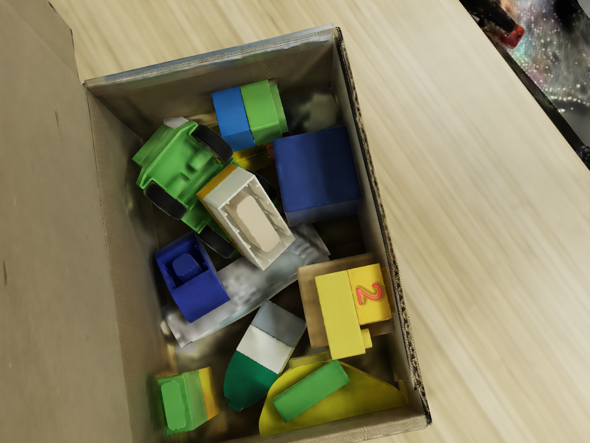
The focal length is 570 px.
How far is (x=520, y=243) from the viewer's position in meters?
0.415

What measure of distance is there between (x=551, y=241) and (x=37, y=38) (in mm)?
356

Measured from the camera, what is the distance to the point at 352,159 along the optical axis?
0.374m

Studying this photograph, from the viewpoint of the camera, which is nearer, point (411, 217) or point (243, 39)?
point (411, 217)

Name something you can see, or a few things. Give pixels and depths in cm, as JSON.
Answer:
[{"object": "yellow toy block", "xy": [343, 290], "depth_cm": 32.4}, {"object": "small green bar", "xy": [333, 374], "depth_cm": 35.1}, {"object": "white toy brick", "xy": [229, 192], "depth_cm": 35.1}, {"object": "dark blue block", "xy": [310, 177], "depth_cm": 37.3}]

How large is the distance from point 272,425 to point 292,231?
0.428 ft

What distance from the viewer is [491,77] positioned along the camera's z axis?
441 millimetres

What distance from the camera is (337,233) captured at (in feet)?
1.373

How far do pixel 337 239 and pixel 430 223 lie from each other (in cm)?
7.0

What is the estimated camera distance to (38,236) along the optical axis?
0.238 m

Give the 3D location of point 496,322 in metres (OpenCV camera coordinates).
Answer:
(0.144, 0.072, 0.405)

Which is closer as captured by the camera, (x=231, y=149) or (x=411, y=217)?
(x=231, y=149)

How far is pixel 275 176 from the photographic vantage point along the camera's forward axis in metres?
0.430

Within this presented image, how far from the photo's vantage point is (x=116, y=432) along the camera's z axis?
0.929 ft

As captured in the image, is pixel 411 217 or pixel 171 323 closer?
pixel 171 323

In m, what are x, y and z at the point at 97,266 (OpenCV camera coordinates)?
(-0.105, 0.024, 0.302)

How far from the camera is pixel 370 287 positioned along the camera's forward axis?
0.323 m

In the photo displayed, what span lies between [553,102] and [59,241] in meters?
0.500
